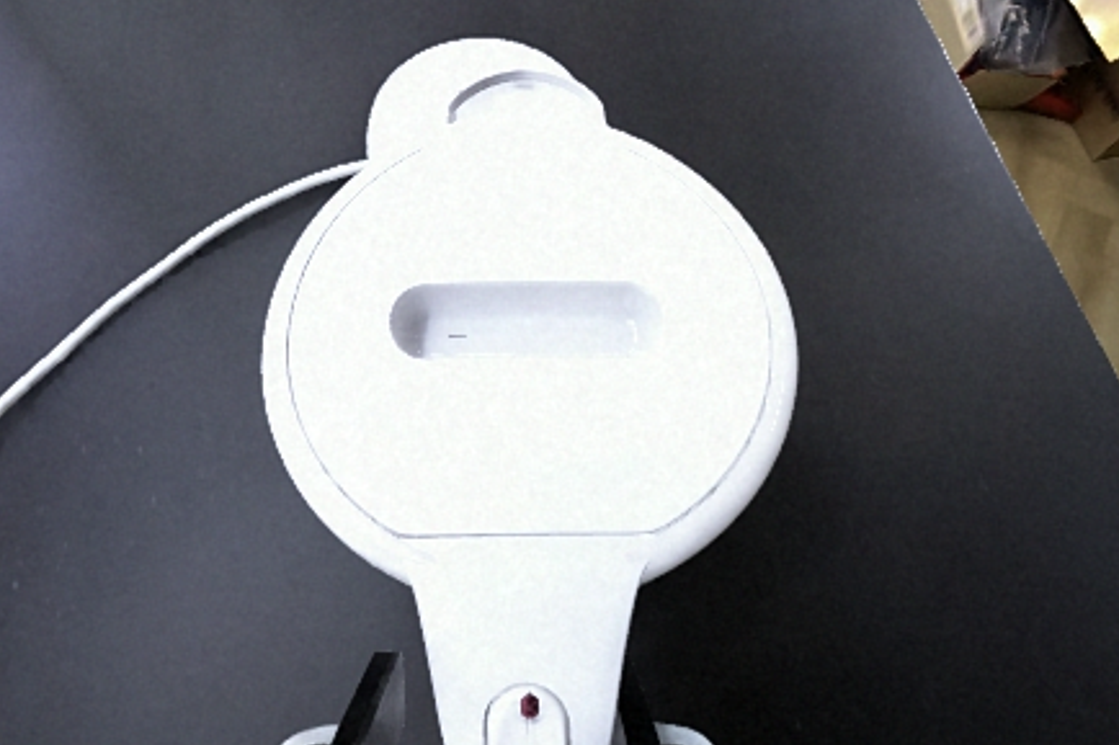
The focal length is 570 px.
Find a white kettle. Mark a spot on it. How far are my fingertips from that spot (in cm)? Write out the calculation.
Where the fingertips would meet: at (502, 676), depth ≈ 15.9 cm
White kettle: at (449, 424), depth ≈ 12.0 cm
Ahead = object depth - fingertip depth = 12.0 - 15.9 = -3.9 cm
Right of the fingertips ≈ -1.0 cm
Down from the fingertips ≈ -6.7 cm
Straight-line distance = √(ahead² + right² + down²) = √((-3.9)² + (-1.0)² + (-6.7)²) = 7.8 cm
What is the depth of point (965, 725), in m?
0.249
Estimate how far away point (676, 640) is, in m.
0.261
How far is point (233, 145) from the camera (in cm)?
34.6
